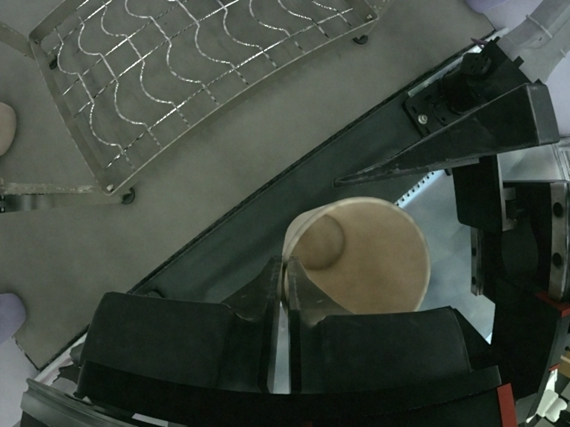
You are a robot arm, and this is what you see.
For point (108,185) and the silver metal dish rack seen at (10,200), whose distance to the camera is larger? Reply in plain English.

Comparing how far point (108,185) and the silver metal dish rack seen at (10,200) are from the camera, the farther is point (108,185).

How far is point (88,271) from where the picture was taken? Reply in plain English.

The camera's distance to point (88,271) comes out to 0.311m.

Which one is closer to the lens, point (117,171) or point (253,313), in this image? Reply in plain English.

In the depth comparison of point (117,171) and point (253,313), the closer one is point (253,313).

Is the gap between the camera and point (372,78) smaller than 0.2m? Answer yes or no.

no

